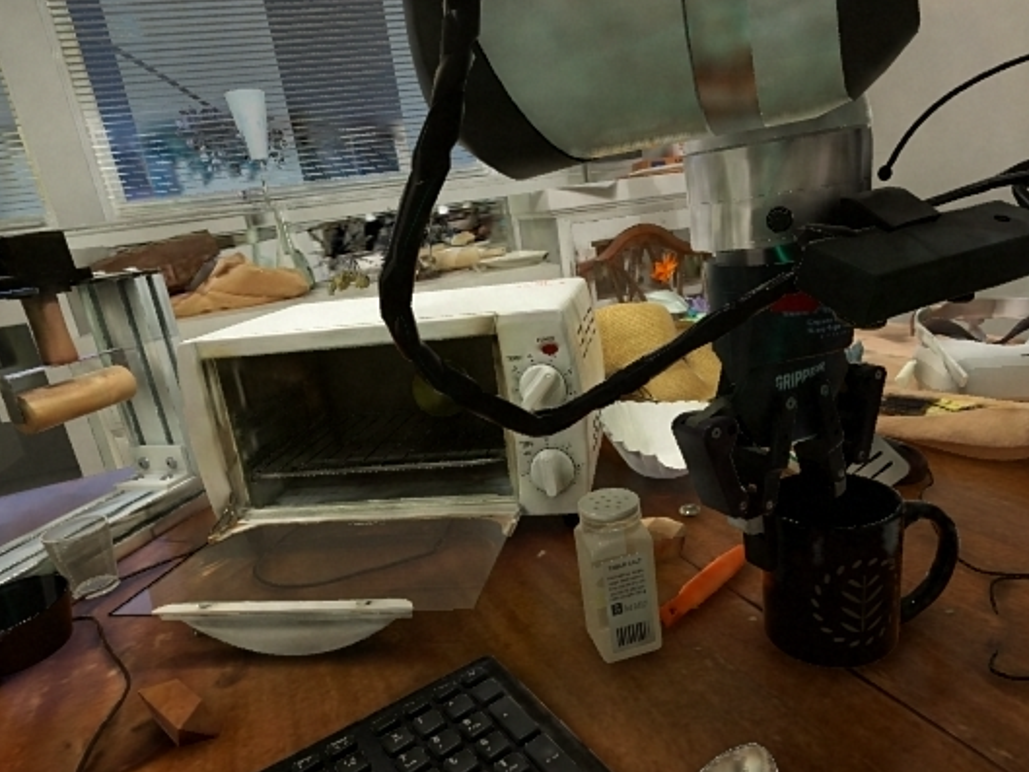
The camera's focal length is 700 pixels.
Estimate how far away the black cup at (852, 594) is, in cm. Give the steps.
Physical size ≈ 11.9 cm
Endpoints: (837, 668), (877, 480)
Apparent size = √((877 − 837)² + (668 − 480)²) = 192 px
Distance from the camera = focal length × physical size / apparent size = 700 × 11.9 / 192 = 43.4 cm
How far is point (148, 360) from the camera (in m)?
0.75
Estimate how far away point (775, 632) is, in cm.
44.5
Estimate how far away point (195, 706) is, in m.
0.43
